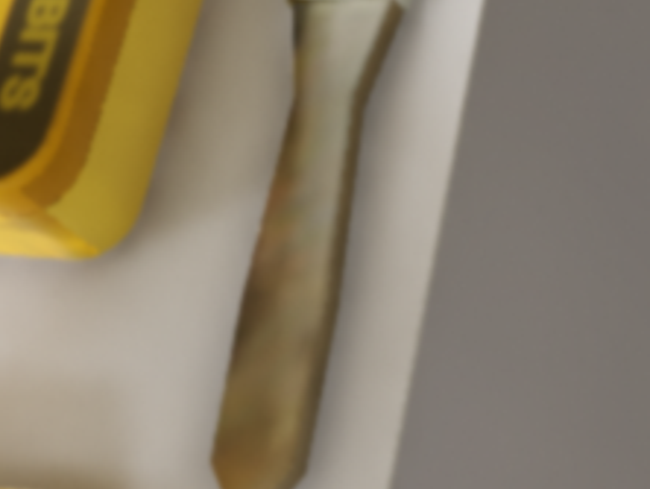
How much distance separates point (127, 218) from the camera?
1.161ft

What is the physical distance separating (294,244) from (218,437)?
0.136 ft

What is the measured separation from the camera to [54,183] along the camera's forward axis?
334 millimetres

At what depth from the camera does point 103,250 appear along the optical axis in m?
0.356

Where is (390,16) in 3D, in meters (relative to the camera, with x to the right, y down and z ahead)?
(0.014, -0.048, 0.347)

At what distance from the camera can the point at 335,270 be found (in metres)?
0.327

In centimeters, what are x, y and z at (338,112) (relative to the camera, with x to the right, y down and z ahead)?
(0.3, -2.7, 33.9)

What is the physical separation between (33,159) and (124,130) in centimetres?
2.6

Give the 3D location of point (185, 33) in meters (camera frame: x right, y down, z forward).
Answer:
(-0.030, -0.046, 0.369)

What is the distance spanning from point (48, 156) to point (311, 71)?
0.186 feet

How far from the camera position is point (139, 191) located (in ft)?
1.168

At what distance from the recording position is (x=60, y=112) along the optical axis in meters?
0.333

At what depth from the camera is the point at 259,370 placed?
32.1 centimetres

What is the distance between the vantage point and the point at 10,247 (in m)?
0.361

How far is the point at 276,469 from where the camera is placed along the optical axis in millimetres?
310
